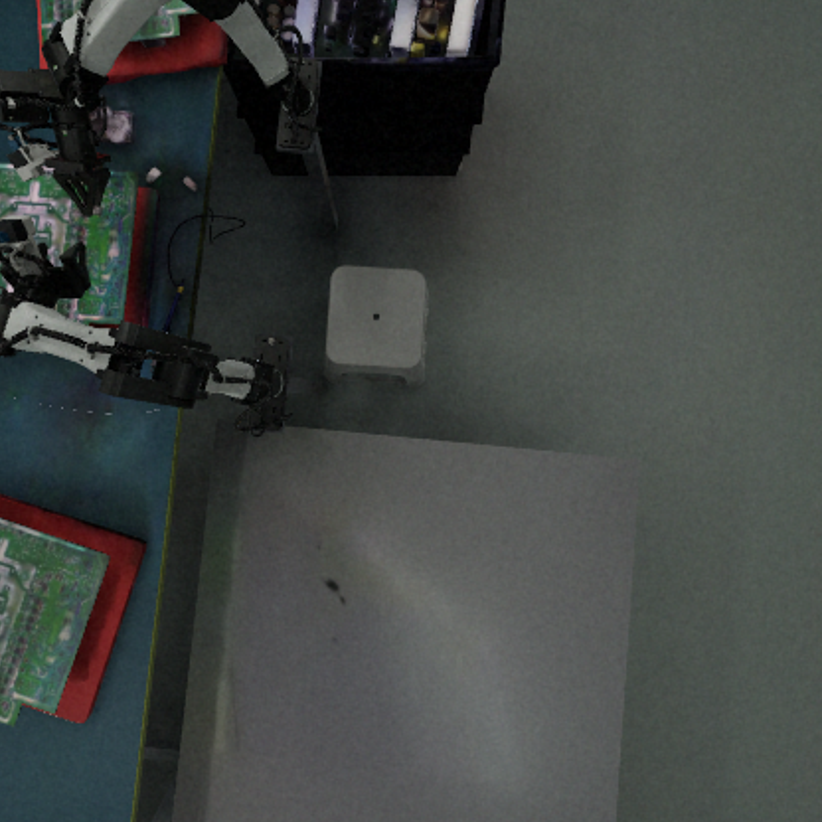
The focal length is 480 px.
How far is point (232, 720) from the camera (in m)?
1.26
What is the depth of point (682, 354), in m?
1.81
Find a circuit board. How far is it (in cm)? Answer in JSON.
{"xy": [18, 641], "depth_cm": 92.0}
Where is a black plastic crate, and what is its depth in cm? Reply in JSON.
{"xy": [370, 105], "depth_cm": 138.7}
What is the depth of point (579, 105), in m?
1.86
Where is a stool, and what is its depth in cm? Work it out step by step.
Position in the image: (388, 289)
Edges: (328, 323), (426, 329)
Span in pixels = sqrt((426 - 328)^2 + (329 - 323)^2) = 98 px
True span: about 27.8 cm
Depth = focal length * true span / span in pixels = 480 * 27.8 / 98 = 136.2 cm
